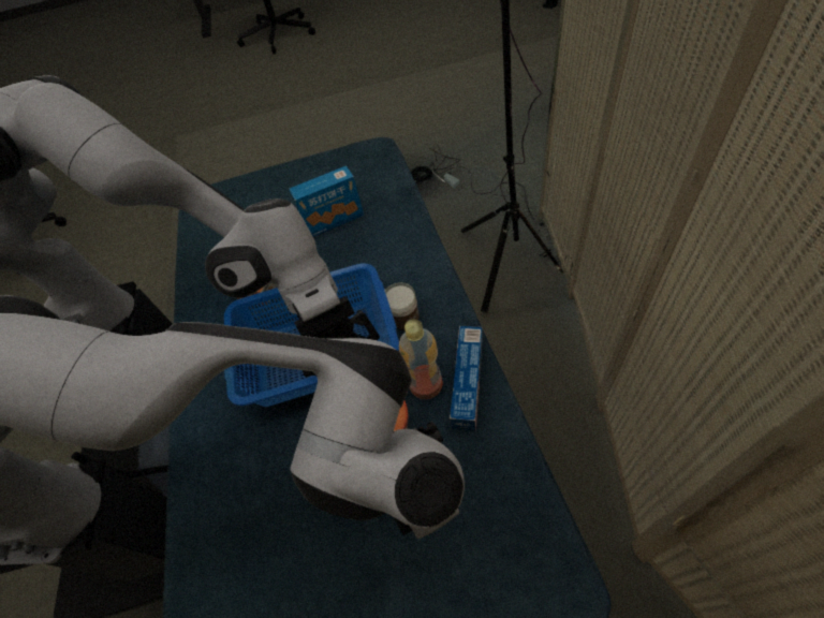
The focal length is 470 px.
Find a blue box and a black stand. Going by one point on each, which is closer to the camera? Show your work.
Blue box: pixel (325, 211), depth: about 126.9 cm
Black stand: pixel (510, 157), depth: about 164.0 cm
Comparison: 126.9 < 164.0
Closer to the camera: blue box
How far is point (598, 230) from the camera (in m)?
1.54
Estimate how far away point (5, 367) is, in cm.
40.3
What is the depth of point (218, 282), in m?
0.74
